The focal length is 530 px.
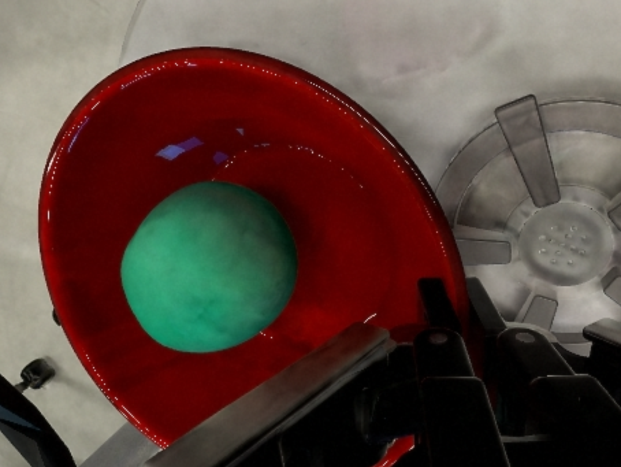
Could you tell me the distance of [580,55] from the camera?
22.7cm

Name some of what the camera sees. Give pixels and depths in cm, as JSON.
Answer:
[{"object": "green ball", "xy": [193, 249], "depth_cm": 17.4}]

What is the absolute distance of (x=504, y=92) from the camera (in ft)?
0.80

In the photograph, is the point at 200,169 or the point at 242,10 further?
the point at 242,10

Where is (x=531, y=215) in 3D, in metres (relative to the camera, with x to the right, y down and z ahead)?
(0.103, -0.008, 0.242)

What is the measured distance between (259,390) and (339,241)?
4.59 inches

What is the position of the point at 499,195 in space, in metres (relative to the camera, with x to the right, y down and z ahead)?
(0.090, -0.018, 0.249)

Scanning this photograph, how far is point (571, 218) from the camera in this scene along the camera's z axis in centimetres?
23.5

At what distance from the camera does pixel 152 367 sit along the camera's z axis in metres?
0.23

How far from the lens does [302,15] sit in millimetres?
269

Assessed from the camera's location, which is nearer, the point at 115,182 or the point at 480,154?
the point at 115,182

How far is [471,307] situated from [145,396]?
142 mm

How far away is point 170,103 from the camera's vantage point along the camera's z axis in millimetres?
186

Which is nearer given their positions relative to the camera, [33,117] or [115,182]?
[115,182]

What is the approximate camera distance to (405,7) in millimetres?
249

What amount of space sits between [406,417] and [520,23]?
0.19 meters

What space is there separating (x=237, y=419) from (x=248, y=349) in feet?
0.48

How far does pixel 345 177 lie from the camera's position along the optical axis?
7.95 inches
